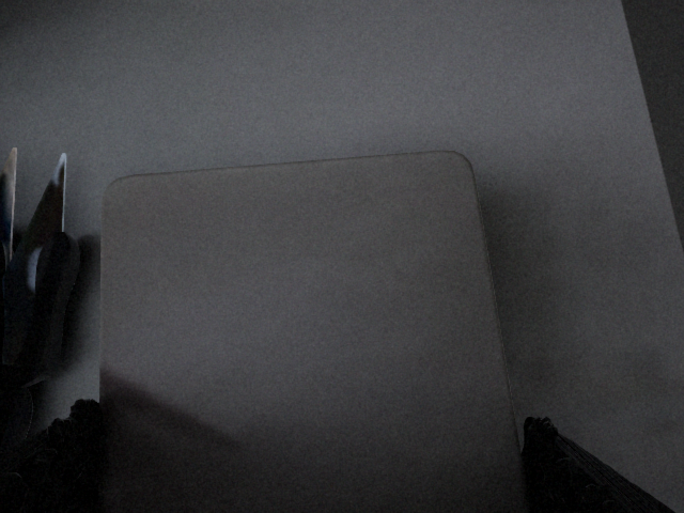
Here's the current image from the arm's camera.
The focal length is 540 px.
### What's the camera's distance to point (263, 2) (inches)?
6.3

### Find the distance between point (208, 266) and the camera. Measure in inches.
3.8

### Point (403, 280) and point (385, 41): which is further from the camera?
point (385, 41)

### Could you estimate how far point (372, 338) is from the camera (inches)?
3.7

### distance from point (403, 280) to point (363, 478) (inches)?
1.3

